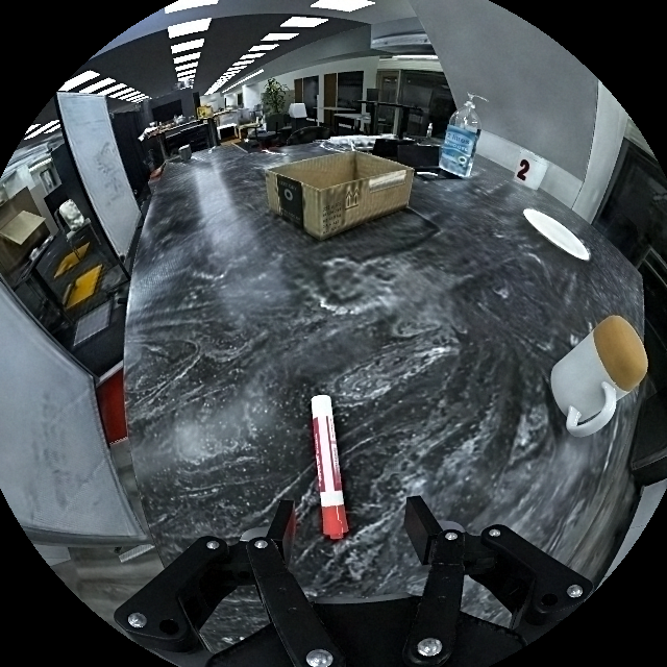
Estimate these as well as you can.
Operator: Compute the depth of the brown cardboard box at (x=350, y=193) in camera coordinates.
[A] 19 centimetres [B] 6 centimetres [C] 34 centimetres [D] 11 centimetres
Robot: C
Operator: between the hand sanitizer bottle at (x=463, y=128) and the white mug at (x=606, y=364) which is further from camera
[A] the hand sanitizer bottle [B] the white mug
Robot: A
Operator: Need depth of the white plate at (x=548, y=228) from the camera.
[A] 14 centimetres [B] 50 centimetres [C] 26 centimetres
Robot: B
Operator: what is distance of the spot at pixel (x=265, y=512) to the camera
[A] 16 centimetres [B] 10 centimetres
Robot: A
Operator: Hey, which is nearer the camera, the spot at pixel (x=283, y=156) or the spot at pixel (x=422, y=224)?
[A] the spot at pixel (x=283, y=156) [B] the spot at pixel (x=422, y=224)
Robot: B
